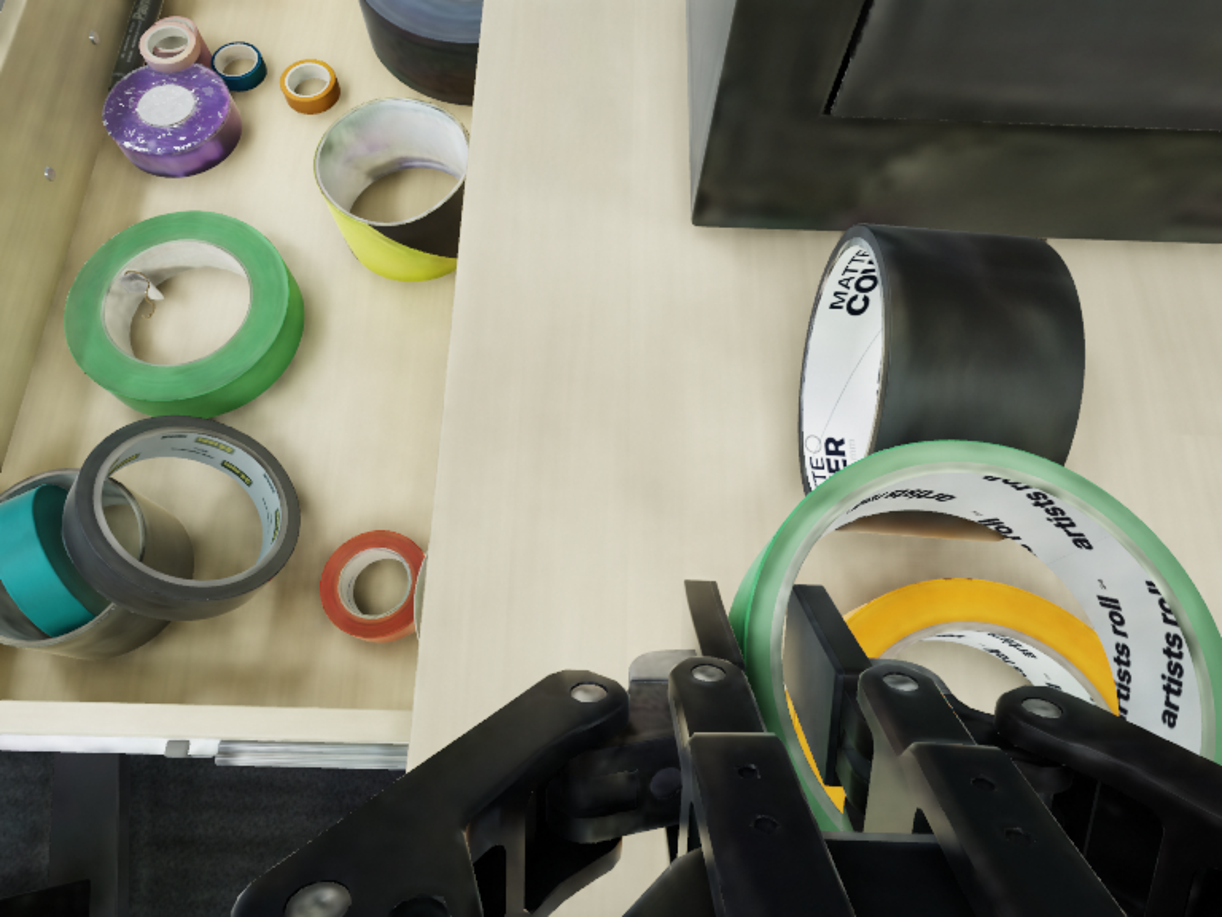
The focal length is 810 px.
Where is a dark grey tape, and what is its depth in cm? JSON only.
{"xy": [104, 565], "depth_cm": 33.6}
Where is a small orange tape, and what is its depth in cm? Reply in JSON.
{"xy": [322, 67], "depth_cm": 51.4}
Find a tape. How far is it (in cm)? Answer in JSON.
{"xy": [387, 249], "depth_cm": 44.2}
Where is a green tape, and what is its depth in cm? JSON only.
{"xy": [169, 249], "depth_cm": 45.1}
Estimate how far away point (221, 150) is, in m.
0.493
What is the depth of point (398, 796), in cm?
9.3
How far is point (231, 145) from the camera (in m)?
0.499
